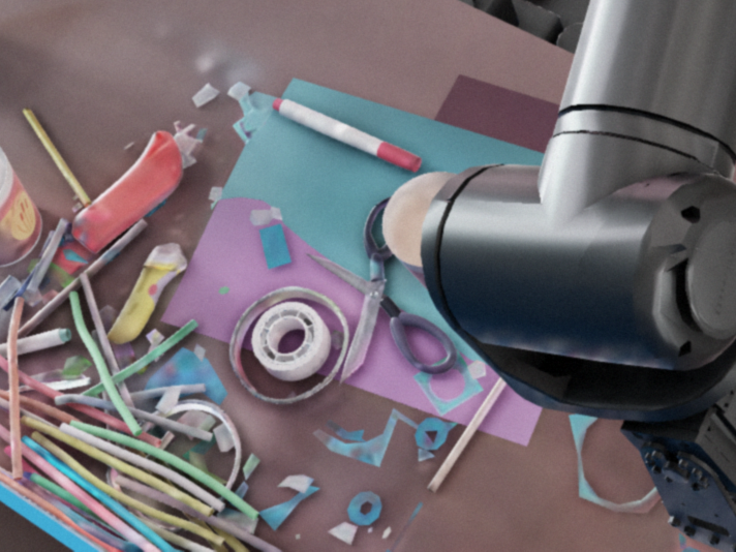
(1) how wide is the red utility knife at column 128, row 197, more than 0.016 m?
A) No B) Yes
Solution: B)
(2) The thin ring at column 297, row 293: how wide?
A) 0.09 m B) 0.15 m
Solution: A)
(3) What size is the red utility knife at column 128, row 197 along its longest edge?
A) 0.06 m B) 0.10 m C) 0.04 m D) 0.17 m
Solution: B)
